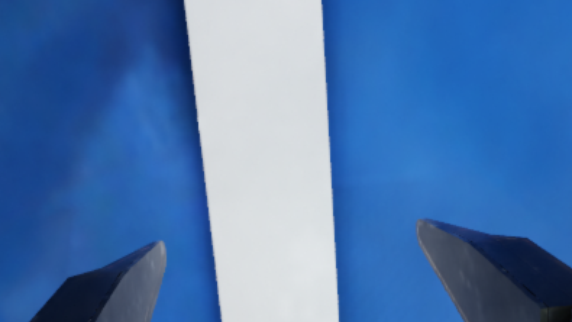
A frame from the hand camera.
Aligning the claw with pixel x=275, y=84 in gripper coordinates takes 0.3 centimetres to the left and 4.2 centimetres up.
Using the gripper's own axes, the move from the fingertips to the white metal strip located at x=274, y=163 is 0.4 centimetres to the left, 1.4 centimetres up and 3.4 centimetres forward.
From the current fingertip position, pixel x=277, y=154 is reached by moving 0.3 centimetres to the left, 1.7 centimetres up and 3.4 centimetres forward.
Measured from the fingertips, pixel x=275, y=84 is 5.4 centimetres away.
